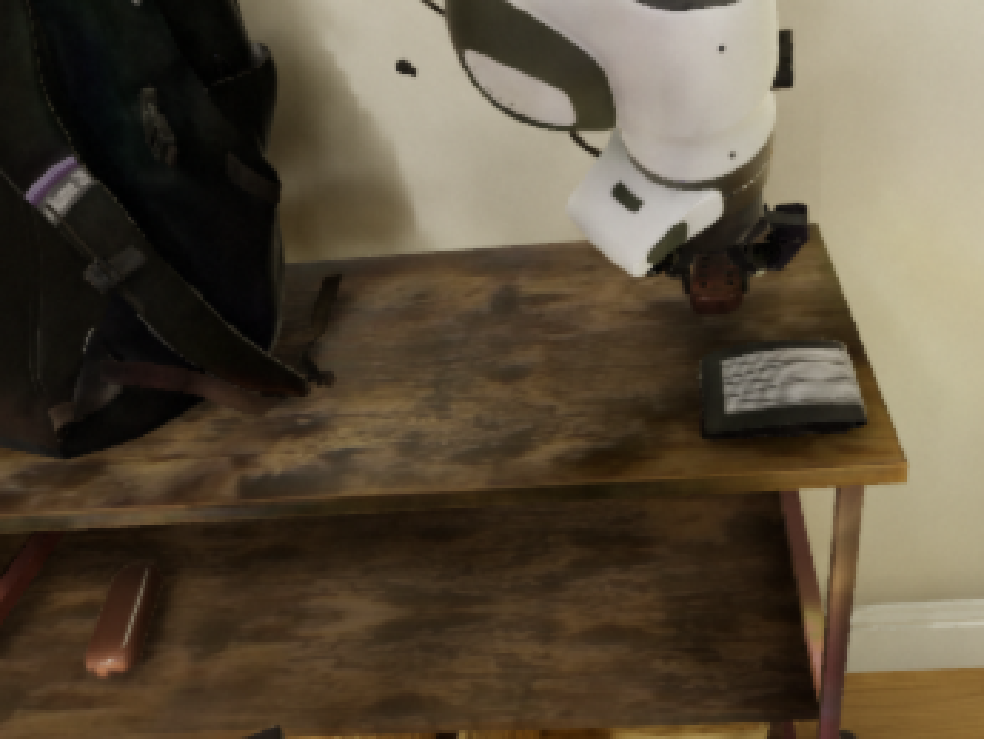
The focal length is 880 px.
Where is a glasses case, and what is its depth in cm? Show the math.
Location: (129, 632)
Opposite edges: (105, 678), (144, 562)
Apparent size = √((144 − 105)² + (678 − 562)²) = 122 px
Real size ≈ 13.4 cm
Depth = focal length × real size ÷ apparent size = 880 × 13.4 ÷ 122 = 96.7 cm
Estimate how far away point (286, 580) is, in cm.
96.5
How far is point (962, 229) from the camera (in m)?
0.897
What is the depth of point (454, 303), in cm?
80.0
